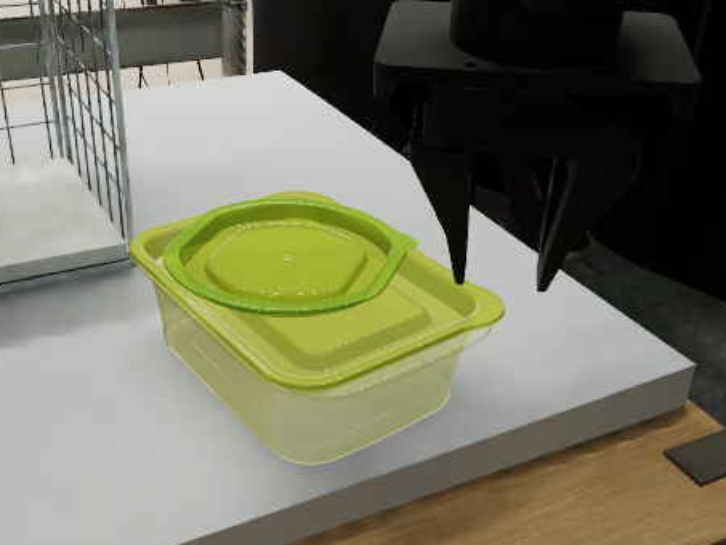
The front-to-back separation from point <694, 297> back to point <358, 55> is 0.51 m.
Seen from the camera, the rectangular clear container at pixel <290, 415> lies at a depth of 0.34 m.
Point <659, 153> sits 1.42 m from the camera.
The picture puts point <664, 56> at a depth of 0.30 m.
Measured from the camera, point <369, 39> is 2.23 m away.
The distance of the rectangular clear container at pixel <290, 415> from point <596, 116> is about 0.15 m.
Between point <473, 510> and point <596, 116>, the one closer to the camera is point <596, 116>.
